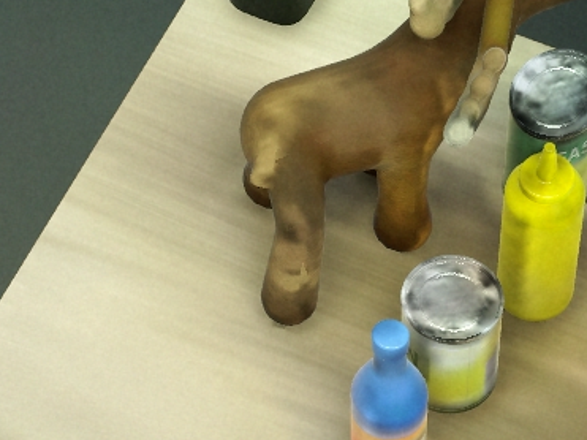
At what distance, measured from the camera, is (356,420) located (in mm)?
1196

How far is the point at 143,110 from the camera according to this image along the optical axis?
1.352 meters

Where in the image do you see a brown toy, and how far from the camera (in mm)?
(333,125), 1237 mm

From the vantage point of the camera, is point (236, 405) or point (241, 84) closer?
point (236, 405)

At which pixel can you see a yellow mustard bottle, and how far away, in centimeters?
(541,201), 120.5 centimeters

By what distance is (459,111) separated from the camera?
1177 mm

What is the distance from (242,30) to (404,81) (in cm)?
16.4

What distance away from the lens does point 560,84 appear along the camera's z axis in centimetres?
126.9

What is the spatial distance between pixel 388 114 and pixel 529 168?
2.78 inches

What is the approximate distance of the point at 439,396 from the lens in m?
1.244

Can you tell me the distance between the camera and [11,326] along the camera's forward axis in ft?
4.217

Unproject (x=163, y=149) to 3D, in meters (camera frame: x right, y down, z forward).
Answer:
(-0.063, -0.034, 1.339)

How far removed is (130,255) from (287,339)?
0.289 ft

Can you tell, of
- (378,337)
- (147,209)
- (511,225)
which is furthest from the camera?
(147,209)

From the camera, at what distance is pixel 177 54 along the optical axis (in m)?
1.370

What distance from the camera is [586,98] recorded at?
4.148 feet

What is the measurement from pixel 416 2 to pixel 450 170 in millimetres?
147

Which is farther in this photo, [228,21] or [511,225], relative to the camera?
[228,21]

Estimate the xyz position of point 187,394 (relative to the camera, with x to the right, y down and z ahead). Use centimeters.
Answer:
(-4.9, 8.0, 126.4)
